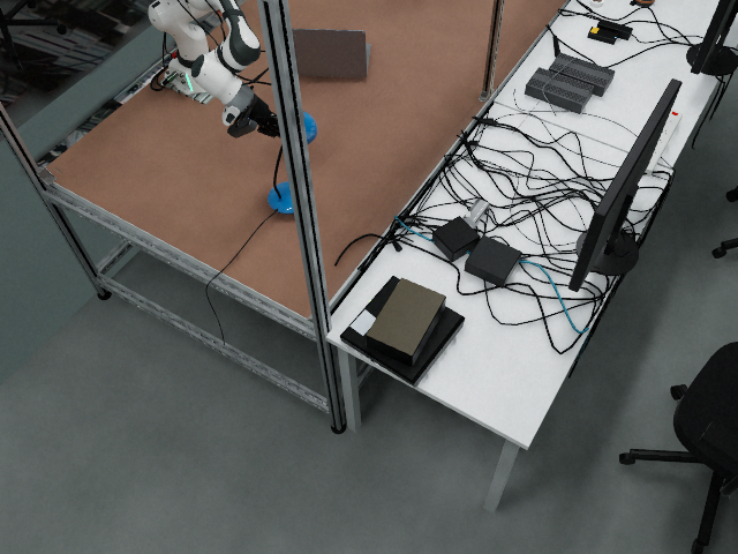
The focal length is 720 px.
Of the two, the spot at column 679, row 66 and the box located at column 392, row 328, the farther is the spot at column 679, row 66.
Measured from the camera, the laptop located at column 354, row 52 is two hundred seventy-six centimetres away.
From the look of it, the desk cables located at column 590, row 201 are two hundred forty-five centimetres from the camera.
From the look of it, the spot at column 363, row 264 is two hundred thirty-three centimetres from the camera.
